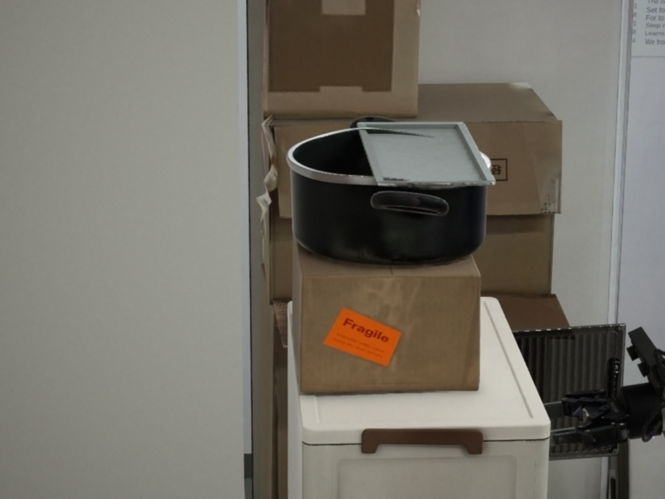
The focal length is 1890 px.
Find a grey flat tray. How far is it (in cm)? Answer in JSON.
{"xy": [412, 160], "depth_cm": 237.4}
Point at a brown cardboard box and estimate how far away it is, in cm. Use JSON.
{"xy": [404, 349], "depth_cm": 232.9}
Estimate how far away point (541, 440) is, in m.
2.25
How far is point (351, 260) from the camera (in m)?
2.33
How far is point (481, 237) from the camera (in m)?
2.38
